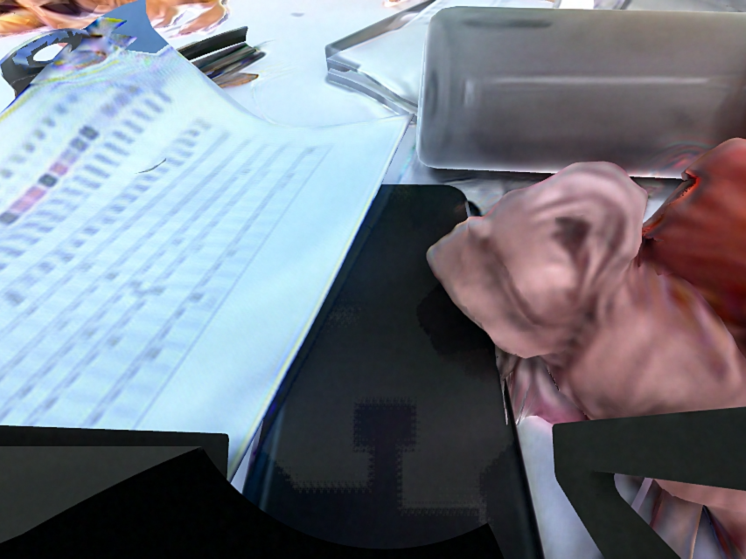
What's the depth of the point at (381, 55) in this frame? 21.9 centimeters
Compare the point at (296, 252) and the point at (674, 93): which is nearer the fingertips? the point at (296, 252)
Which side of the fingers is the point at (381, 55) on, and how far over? 0.4 centimeters to the left
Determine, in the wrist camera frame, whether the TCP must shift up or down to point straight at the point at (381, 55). up
